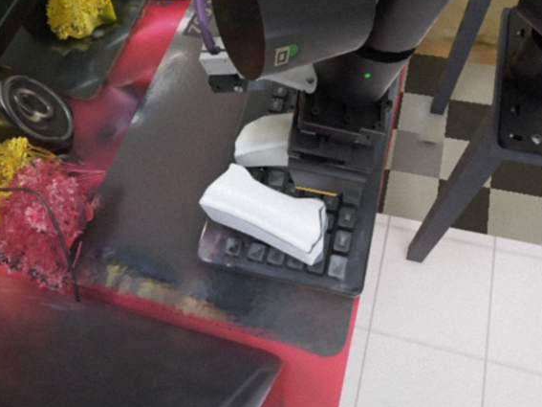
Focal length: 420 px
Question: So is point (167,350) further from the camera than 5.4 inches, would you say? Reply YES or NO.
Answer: YES

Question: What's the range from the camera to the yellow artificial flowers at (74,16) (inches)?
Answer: The distance from the camera to the yellow artificial flowers at (74,16) is 20 inches.

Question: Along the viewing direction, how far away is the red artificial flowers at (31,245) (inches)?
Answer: The distance between the camera and the red artificial flowers at (31,245) comes out to 15 inches.

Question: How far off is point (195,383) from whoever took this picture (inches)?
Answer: The picture puts point (195,383) at a depth of 10 inches.

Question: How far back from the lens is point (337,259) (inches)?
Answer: Seen from the camera, point (337,259) lies at a depth of 15 inches.

